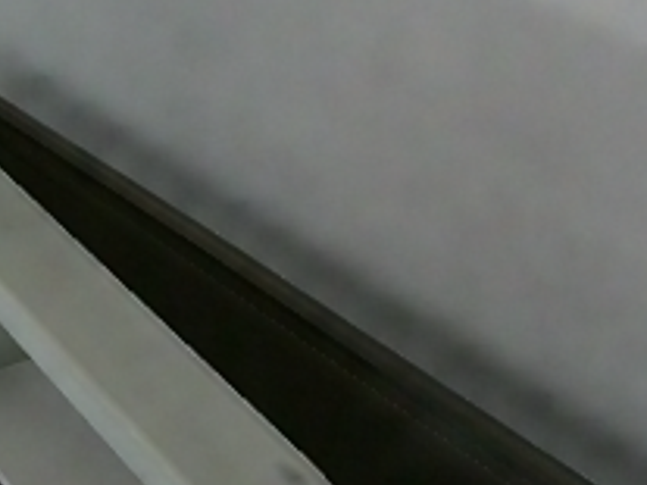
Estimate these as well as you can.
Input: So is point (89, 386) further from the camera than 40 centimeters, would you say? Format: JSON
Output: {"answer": false}
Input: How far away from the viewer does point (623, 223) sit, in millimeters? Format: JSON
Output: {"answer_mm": 206}
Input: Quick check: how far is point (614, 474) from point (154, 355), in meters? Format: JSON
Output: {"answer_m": 0.073}
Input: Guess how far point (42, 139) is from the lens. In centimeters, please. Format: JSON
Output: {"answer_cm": 30.4}
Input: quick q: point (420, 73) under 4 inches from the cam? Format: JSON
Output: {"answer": false}
